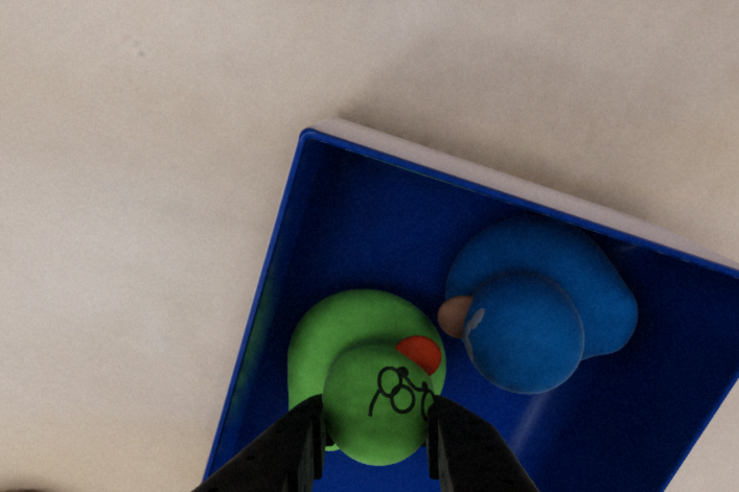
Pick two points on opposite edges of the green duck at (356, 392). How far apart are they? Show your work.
Real size ≈ 4.1 cm
Endpoints: (338, 448), (389, 292)
Apparent size = √((389 − 338)² + (448 − 292)²) = 164 px
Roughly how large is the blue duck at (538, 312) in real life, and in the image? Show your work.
Real size ≈ 4.1 cm
Endpoints: (478, 232), (578, 364)
Apparent size = √((578 − 478)² + (364 − 232)²) = 166 px
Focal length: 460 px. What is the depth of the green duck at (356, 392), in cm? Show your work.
Depth = focal length × real size ÷ apparent size = 460 × 4.1 ÷ 164 = 11.5 cm
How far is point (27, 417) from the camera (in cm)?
15.7
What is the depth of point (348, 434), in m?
0.10
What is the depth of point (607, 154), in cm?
12.9
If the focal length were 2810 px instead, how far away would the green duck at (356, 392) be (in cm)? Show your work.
Depth = focal length × real size ÷ apparent size = 2810 × 4.1 ÷ 164 = 70.2 cm
